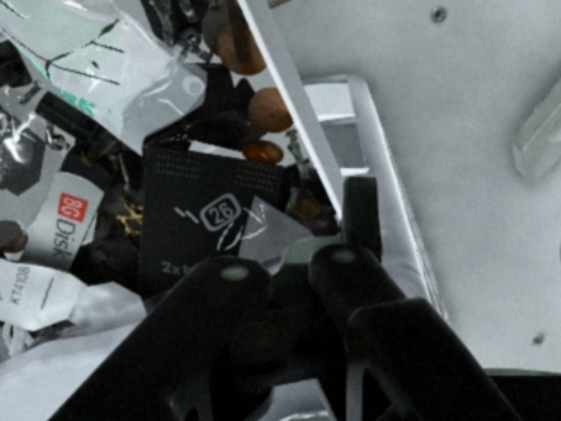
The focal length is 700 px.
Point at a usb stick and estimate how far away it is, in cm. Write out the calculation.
Location: (67, 228)
Edge pixels: (46, 200), (93, 220)
Apparent span = √((93 − 46)² + (220 − 200)²) = 51 px
Real span ≈ 1.7 cm
Distance from the camera = focal length × real span / apparent span = 700 × 1.7 / 51 = 23.3 cm
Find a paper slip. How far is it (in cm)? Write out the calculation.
Location: (29, 309)
Edge pixels: (29, 330), (32, 261)
Apparent span = √((32 − 29)² + (330 − 261)²) = 69 px
Real span ≈ 2.4 cm
Distance from the camera = focal length × real span / apparent span = 700 × 2.4 / 69 = 24.3 cm
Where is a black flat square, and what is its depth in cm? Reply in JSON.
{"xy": [200, 196], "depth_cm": 23.8}
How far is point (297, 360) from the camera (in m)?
0.120
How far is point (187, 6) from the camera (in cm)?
21.3
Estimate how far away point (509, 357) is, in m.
0.462
